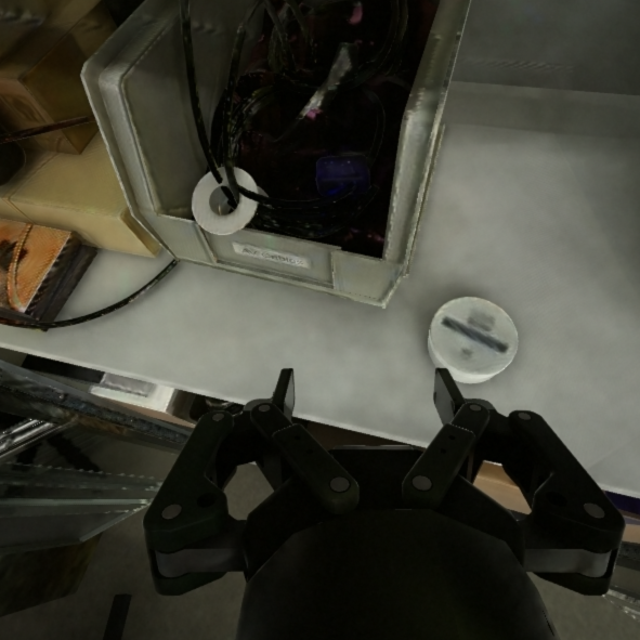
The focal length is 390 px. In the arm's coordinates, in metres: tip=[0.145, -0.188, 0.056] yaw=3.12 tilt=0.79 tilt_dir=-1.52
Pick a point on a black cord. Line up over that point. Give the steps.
Black cord: pixel (8, 323)
Spot straight below the gripper: (364, 407)
Offset right in the image: about -0.286 m
Offset up in the image: about 0.062 m
Image right, in the arm's axes = (cos(yaw), sin(yaw)) = (cos(3.12), sin(3.12)) = (-1.000, 0.022)
Image up, in the arm's axes = (-sin(yaw), cos(yaw)) = (-0.022, -1.000)
Move = offset right * image right + offset up * image up = -0.286 * (-1.000, 0.022) + 0.062 * (-0.022, -1.000) = (0.285, -0.068) m
Goal = tip + move = (0.145, -0.188) + (0.285, -0.068) = (0.430, -0.256) m
Length of the move = sqrt(0.285^2 + (-0.068)^2) = 0.293 m
Lined up to begin with (within 0.02 m)? 0.293 >= 0.02, so no
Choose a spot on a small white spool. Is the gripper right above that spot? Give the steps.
Small white spool: pixel (210, 210)
Spot straight below the gripper: (364, 407)
Offset right in the image: about -0.107 m
Offset up in the image: about 0.121 m
Image right, in the arm's axes = (cos(yaw), sin(yaw)) = (cos(3.12), sin(3.12)) = (-1.000, 0.022)
Image up, in the arm's axes = (-sin(yaw), cos(yaw)) = (-0.022, -1.000)
Move = offset right * image right + offset up * image up = -0.107 * (-1.000, 0.022) + 0.121 * (-0.022, -1.000) = (0.104, -0.123) m
Goal = tip + move = (0.145, -0.188) + (0.104, -0.123) = (0.249, -0.311) m
Length of the move = sqrt(0.104^2 + (-0.123)^2) = 0.161 m
Lined up (within 0.02 m)? 0.161 >= 0.02, so no
